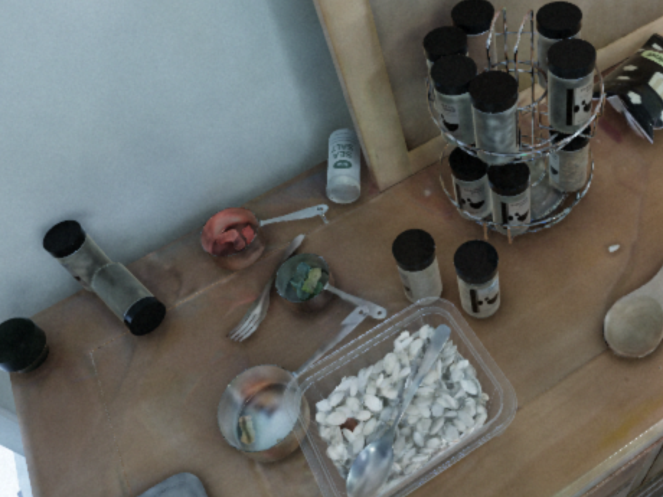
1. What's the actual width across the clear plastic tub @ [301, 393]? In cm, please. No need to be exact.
18cm.
